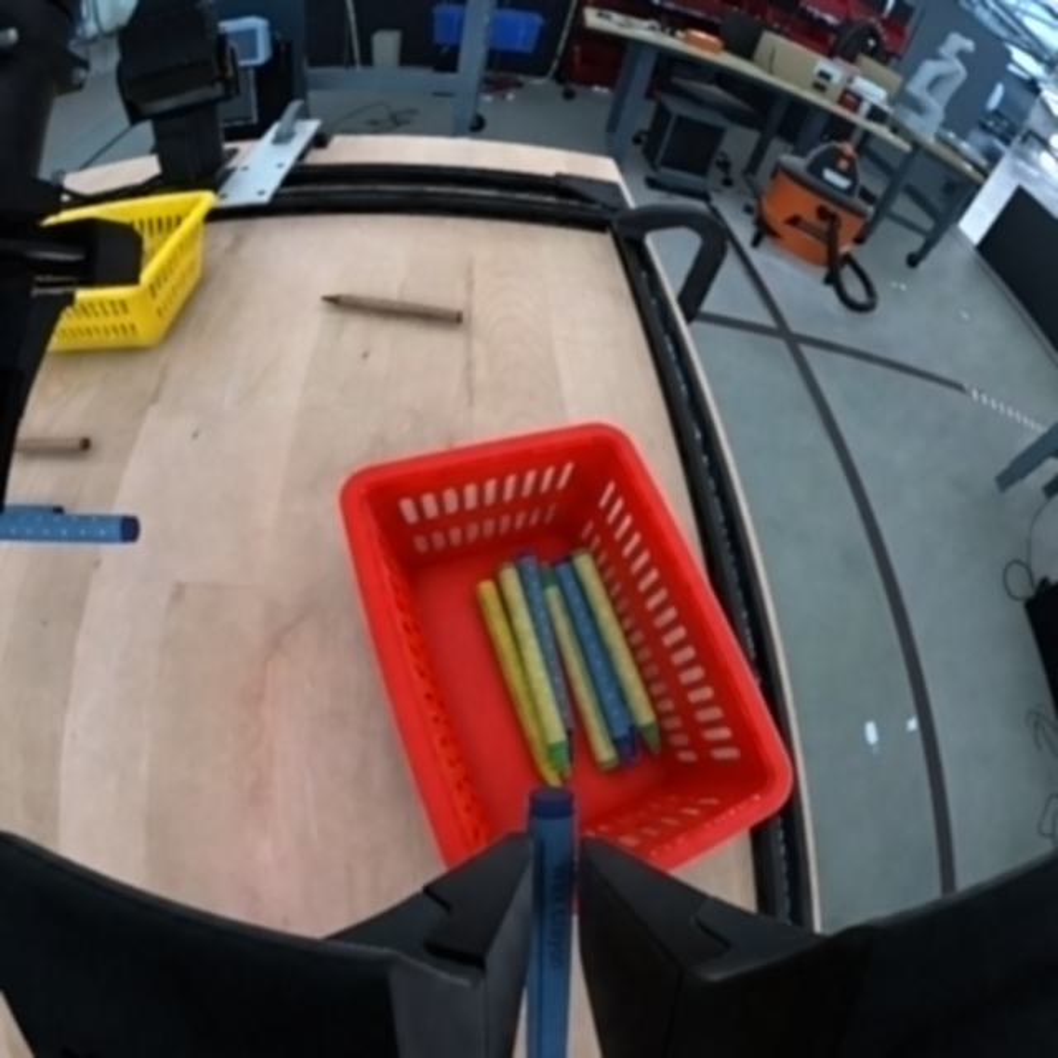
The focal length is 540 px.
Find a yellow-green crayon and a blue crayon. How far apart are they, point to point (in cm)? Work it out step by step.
Yellow-green crayon: pixel (552, 736), depth ≈ 19.1 cm
Blue crayon: pixel (609, 714), depth ≈ 20.0 cm
Difference across the image ≈ 2.3 cm
Depth difference = 20.0 - 19.1 = 0.9 cm
Straight-line distance = √(difference across the image² + depth difference²) = √(2.3² + 0.9²) = 2.5 cm
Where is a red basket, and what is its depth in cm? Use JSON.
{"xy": [419, 619], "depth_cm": 21.9}
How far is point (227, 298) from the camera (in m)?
0.298
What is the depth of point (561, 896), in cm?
7.2
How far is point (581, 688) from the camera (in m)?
0.209
